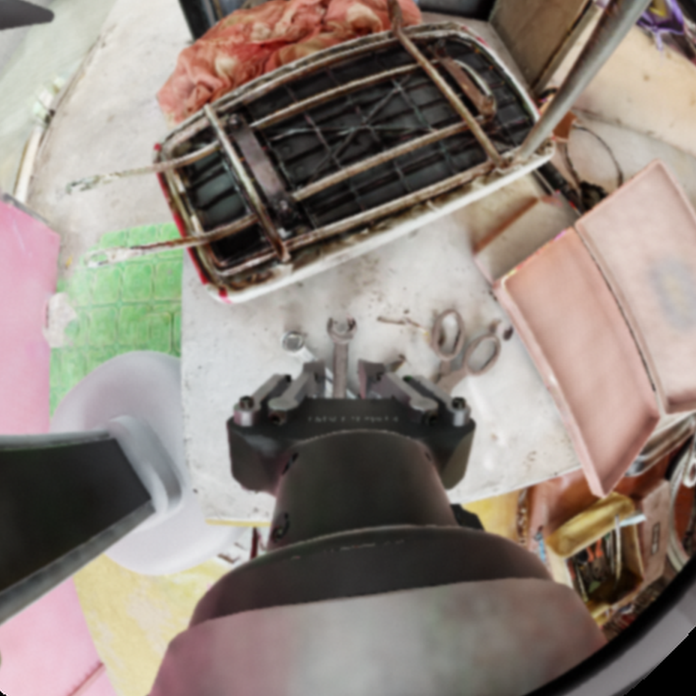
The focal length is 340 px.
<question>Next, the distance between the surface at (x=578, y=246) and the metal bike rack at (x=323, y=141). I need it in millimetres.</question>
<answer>I get 259 mm.</answer>
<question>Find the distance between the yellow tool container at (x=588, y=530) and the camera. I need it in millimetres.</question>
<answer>About 484 mm.</answer>
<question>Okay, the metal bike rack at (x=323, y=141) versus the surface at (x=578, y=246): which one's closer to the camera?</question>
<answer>The metal bike rack at (x=323, y=141) sits closer.</answer>
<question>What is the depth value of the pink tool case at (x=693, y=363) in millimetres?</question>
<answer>223 mm, roughly.</answer>
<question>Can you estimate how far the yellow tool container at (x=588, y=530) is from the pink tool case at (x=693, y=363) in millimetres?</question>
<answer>Somewhere around 433 mm.</answer>
